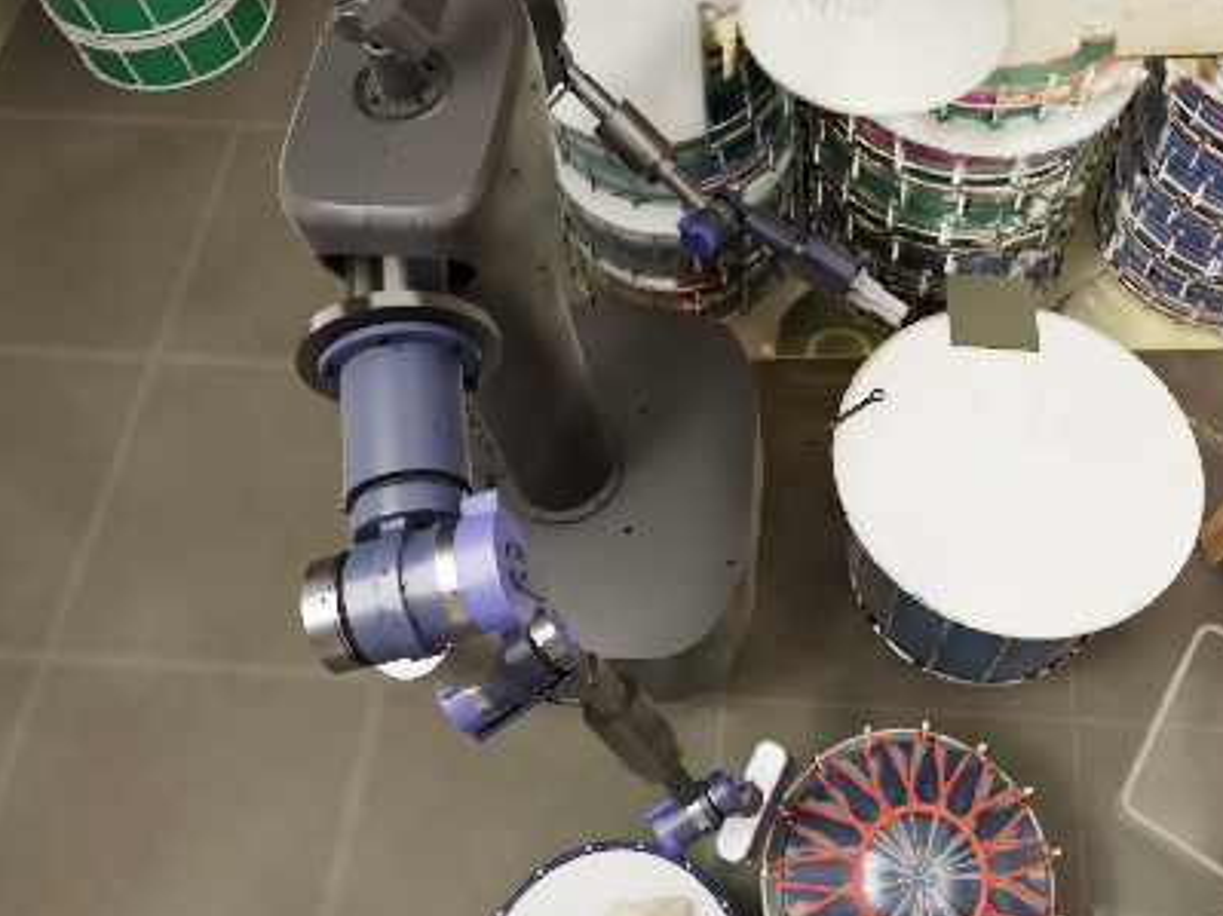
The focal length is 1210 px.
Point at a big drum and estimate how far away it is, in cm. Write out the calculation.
Position in the image: (1006, 531)
Edge pixels: (849, 518), (1200, 465)
Size in pixels = sqrt((1200 - 849)^2 + (518 - 465)^2) = 355 px
Real size: about 53.5 cm
Distance from the camera = focal length * real size / size in pixels = 1210 * 53.5 / 355 = 182.4 cm
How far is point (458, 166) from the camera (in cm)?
105.2
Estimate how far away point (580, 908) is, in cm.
178.0
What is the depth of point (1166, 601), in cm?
215.4
